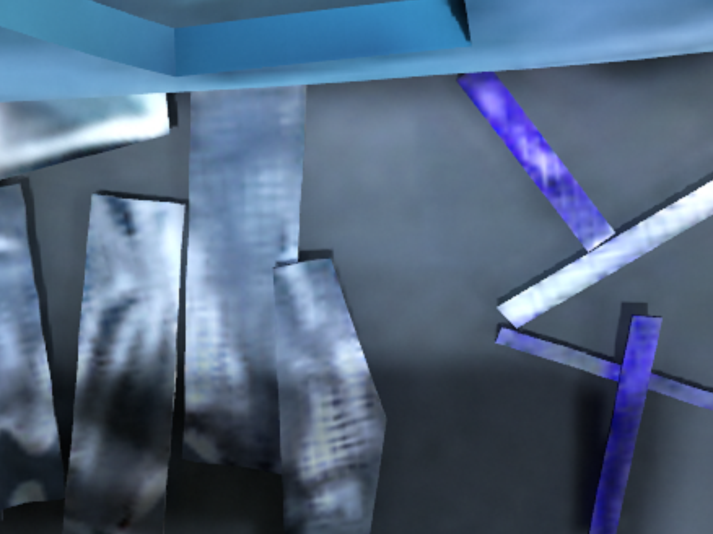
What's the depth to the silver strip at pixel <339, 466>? about 0.126 m
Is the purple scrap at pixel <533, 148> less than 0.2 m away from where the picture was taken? yep
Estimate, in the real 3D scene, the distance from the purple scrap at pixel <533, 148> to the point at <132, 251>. about 0.058 m
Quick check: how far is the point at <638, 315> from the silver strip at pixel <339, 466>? about 0.050 m
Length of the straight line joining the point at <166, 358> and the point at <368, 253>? about 0.034 m
